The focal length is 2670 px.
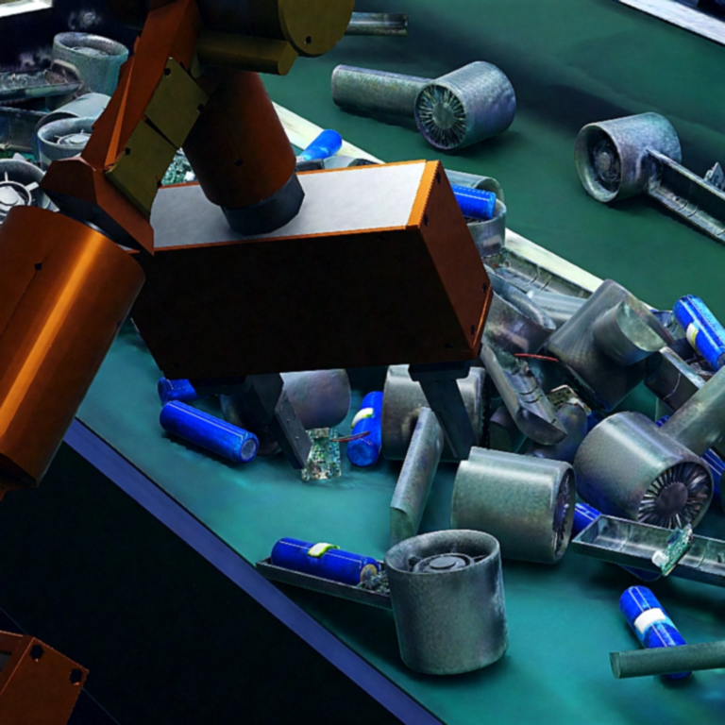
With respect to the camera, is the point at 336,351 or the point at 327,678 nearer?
the point at 336,351

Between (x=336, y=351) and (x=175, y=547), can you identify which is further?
(x=175, y=547)

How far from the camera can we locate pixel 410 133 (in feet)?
6.285

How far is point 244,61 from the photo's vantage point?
3.415 ft

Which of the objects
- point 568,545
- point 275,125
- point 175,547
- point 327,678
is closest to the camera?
point 275,125

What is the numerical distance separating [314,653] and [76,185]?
1721mm

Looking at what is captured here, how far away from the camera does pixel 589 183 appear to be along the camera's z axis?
1.799 meters

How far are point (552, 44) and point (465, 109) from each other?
0.269m

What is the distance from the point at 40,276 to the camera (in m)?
1.003

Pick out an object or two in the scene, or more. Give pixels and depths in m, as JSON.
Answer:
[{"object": "grey fan housing", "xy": [429, 608], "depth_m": 1.218}, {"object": "blue battery", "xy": [697, 317], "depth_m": 1.434}]

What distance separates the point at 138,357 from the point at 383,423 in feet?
0.696

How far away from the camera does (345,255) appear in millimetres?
1160

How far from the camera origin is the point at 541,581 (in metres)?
1.322

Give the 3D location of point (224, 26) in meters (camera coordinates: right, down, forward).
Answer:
(-0.054, -0.132, 1.051)

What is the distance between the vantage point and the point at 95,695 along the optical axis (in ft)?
8.655

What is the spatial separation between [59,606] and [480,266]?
1.663 meters

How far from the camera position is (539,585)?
1318 millimetres

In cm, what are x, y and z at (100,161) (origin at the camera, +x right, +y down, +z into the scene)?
(-10.1, -7.7, 103.2)
